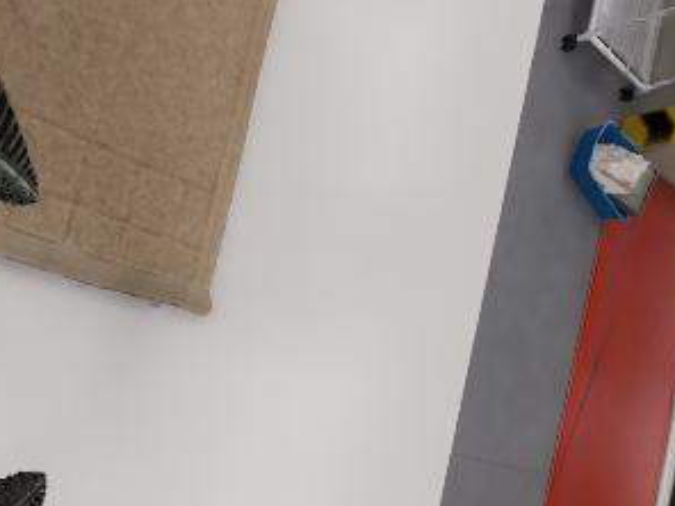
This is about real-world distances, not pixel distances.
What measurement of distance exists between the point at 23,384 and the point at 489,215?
0.38 m

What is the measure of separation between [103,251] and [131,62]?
0.350 feet

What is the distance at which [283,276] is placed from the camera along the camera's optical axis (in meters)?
0.36

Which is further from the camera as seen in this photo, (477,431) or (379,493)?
(477,431)

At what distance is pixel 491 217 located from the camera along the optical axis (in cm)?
49.0

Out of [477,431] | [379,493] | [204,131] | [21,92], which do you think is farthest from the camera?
[477,431]

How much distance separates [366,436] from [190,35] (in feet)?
0.97

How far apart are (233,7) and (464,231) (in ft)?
0.81

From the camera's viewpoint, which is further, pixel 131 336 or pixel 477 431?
pixel 477 431

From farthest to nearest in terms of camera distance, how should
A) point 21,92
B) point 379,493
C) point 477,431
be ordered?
point 477,431 → point 379,493 → point 21,92

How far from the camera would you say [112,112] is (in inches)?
11.57

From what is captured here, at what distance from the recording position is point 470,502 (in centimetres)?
166.4

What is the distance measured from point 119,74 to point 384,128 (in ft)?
0.64

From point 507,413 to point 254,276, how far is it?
5.385ft

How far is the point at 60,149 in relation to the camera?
27.5 cm

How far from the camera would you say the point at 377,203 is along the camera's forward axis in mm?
413

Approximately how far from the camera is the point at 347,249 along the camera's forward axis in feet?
1.29

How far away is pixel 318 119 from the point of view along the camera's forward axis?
0.38 meters

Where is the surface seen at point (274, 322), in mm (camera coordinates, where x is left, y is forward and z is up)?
(42, 353, -47)

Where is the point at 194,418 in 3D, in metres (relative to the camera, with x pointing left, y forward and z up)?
(0.088, 0.314, -0.103)

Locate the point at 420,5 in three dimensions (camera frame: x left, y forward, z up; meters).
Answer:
(-0.059, 0.448, 0.183)

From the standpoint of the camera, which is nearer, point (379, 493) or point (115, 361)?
point (115, 361)

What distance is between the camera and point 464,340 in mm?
464
